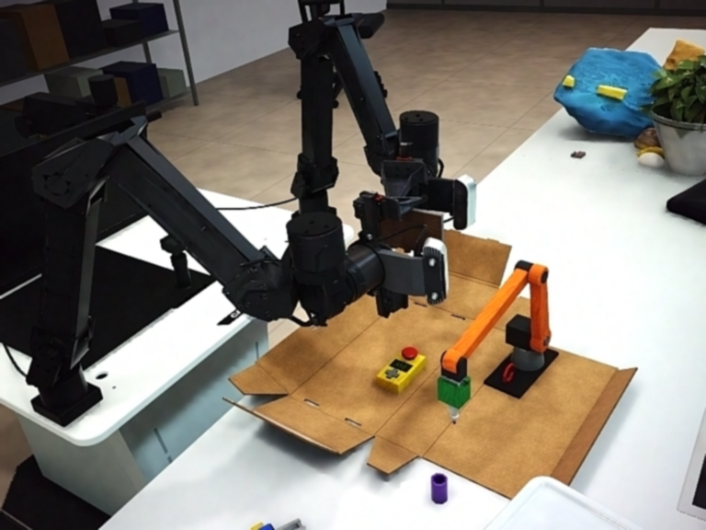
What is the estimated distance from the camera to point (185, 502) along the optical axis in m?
0.795

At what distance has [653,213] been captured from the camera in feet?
4.319

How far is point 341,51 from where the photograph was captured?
1.094 meters

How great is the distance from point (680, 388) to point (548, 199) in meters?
0.596

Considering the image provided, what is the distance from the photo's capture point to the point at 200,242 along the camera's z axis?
2.500 feet

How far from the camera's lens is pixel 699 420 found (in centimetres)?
83.9

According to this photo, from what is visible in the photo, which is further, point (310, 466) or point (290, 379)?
point (290, 379)

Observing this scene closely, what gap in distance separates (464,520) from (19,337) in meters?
0.777

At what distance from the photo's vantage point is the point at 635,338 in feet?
3.245

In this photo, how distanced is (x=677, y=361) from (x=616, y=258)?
0.286 meters

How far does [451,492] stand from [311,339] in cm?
32.9

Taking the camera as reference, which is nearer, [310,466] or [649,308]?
[310,466]

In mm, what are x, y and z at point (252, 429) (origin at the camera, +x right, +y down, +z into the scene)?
(-132, 215, 892)

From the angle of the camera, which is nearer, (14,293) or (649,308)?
(649,308)

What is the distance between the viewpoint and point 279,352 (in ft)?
3.207

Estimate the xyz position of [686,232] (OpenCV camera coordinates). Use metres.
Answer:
(0.607, -0.059, 1.241)

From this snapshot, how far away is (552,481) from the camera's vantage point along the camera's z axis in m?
0.580
